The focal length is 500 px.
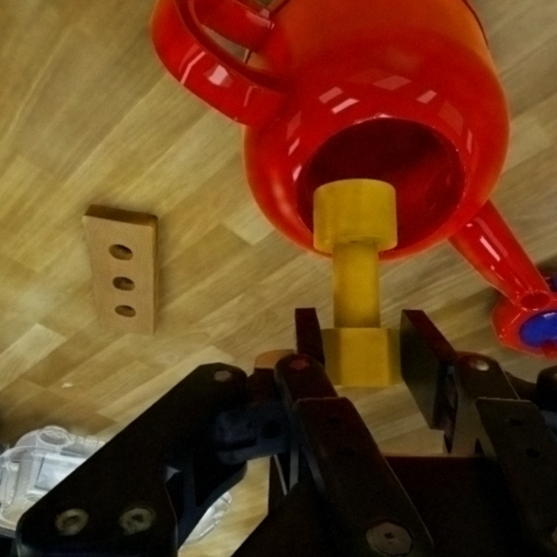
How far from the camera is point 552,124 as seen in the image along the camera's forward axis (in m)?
0.25

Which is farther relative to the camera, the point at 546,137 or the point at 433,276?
the point at 433,276

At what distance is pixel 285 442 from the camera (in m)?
0.12

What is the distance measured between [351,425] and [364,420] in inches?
16.12

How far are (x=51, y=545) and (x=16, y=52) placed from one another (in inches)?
9.07

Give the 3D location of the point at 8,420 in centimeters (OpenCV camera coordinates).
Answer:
(-27.5, 14.4, 50.7)

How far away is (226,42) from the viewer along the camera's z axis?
0.724 feet

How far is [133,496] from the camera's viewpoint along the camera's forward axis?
3.17 inches

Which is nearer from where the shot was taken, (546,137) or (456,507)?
(456,507)

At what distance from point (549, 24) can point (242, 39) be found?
134 millimetres

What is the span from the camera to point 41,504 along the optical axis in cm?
7.8

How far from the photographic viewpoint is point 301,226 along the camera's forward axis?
0.615 ft

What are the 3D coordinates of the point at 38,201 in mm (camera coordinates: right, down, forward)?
(-143, -46, 293)

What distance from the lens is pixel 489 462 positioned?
9.0 centimetres

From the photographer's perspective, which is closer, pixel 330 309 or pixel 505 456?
pixel 505 456

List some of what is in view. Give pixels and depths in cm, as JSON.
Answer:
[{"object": "yellow toy bolt", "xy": [346, 217], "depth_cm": 15.9}, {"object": "red teapot", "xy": [403, 73], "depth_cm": 14.8}, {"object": "brown flat block", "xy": [145, 240], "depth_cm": 29.7}]

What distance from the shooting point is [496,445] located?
0.290 ft
